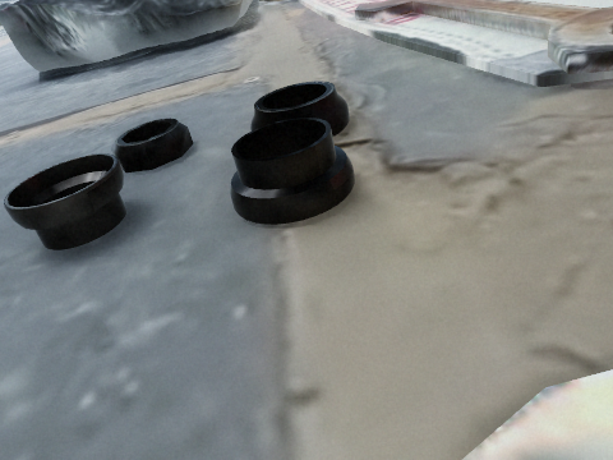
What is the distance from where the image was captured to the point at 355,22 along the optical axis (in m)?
0.34

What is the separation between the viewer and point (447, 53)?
0.23 metres

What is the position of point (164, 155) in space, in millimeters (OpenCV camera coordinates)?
(-59, -31, 200)

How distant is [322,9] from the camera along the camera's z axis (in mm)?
414

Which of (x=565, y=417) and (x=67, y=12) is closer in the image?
(x=565, y=417)

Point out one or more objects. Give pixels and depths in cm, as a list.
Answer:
- black faceted ring (171, 139): 20.0 cm
- rusty brown wrench (604, 49): 16.9 cm
- black headset cup (285, 187): 13.8 cm

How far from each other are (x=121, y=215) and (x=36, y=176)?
3.5 cm

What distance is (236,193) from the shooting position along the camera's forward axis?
14.4 centimetres

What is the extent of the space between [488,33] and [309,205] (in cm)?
16.0

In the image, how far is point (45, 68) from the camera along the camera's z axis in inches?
20.19

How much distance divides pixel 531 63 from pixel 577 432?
165 mm

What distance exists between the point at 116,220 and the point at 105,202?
1.0cm

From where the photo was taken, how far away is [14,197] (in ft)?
0.52

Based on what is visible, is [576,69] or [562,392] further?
[576,69]

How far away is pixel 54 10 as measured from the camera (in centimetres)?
39.9

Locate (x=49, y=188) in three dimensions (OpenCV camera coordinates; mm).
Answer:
(-92, -15, 171)

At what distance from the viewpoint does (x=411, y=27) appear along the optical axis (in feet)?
0.95
